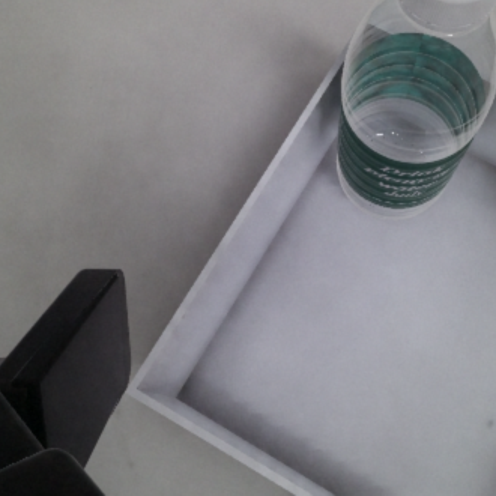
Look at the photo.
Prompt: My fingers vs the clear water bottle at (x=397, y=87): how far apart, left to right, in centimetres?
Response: Looks like 1.7 centimetres to the right.

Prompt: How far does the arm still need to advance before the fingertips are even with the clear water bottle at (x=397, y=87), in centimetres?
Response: About 11.3 centimetres, forward only.

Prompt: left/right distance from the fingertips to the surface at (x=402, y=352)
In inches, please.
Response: Just about 1.2 inches to the right.

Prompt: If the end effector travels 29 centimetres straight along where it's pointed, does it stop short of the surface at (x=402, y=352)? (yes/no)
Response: no

